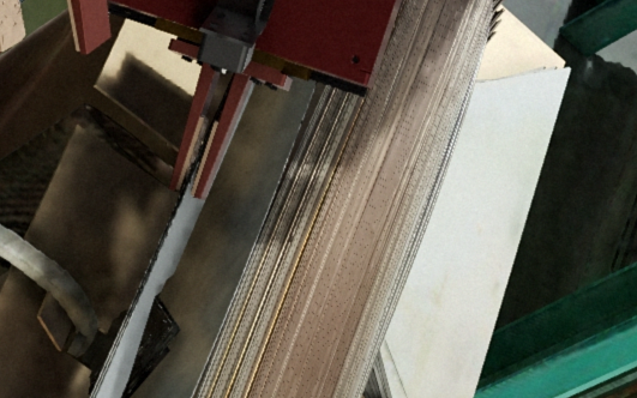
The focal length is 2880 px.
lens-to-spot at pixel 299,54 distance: 144 cm
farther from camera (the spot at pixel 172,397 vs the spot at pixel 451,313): The spot at pixel 451,313
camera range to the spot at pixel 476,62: 164 cm
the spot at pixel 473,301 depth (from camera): 168 cm
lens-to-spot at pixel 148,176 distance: 158 cm
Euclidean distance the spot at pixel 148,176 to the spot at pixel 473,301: 22 cm
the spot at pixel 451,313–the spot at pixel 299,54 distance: 28 cm
